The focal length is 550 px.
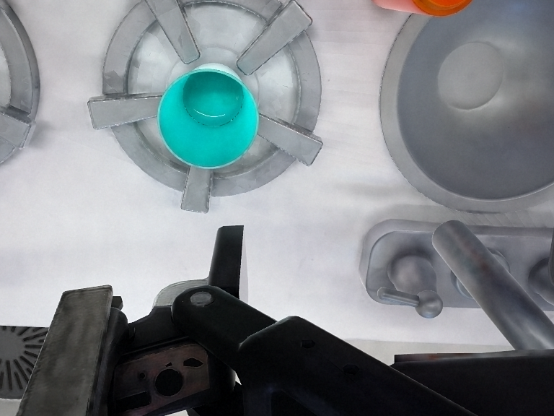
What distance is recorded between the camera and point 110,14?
318 millimetres

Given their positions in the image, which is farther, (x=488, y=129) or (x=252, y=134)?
(x=488, y=129)

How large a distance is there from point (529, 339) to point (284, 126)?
171 mm

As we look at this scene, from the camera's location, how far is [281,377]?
3.31 inches

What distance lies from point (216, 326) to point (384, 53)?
0.275 m

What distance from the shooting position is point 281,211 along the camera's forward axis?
0.372 meters

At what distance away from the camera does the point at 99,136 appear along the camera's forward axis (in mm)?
344

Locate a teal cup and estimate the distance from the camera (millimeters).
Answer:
[200,121], 328 millimeters

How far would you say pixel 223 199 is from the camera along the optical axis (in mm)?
366

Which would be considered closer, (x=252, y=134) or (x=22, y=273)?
(x=252, y=134)

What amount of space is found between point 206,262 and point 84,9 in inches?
7.00

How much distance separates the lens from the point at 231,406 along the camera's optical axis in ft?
0.374

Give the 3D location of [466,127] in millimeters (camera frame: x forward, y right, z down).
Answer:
(418, 142, -60)

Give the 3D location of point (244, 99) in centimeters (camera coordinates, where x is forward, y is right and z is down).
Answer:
(31.9, -1.9, -6.3)

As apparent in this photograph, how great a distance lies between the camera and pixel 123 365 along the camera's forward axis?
3.92 inches

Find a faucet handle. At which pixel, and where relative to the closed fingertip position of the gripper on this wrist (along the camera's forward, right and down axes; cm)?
(410, 279), offset (18.2, 5.1, 3.7)

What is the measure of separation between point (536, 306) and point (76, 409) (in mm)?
210

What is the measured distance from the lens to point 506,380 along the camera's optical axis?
0.088 meters
